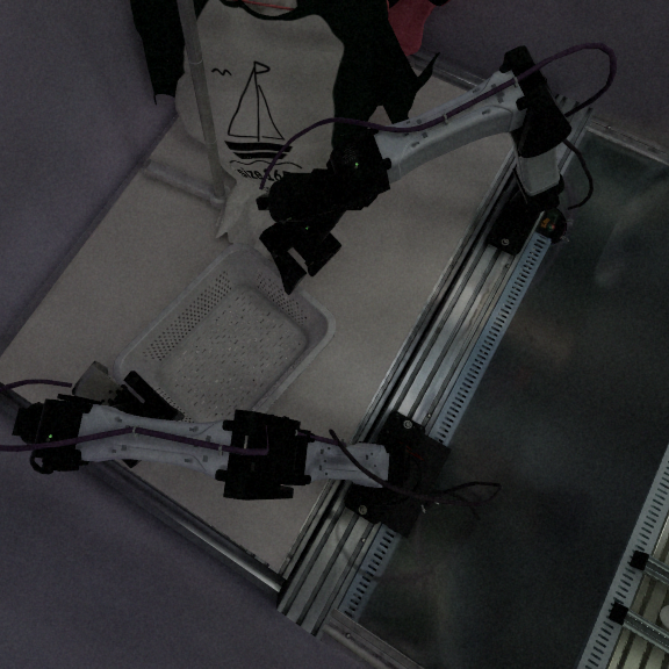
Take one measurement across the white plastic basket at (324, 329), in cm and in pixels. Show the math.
True size ~ 26.8 cm
Opposite edges: (173, 300), (279, 397)
Size in the image = sqrt((279 - 173)**2 + (397 - 300)**2) = 144 px
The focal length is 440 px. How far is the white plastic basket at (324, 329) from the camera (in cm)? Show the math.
Distance = focal length * true size / size in the image = 440 * 26.8 / 144 = 81.9 cm
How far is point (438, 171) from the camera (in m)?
0.985
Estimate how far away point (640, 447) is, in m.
0.823
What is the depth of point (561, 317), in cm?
88.8
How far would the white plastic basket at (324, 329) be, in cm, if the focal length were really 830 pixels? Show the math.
Distance = focal length * true size / size in the image = 830 * 26.8 / 144 = 154.5 cm
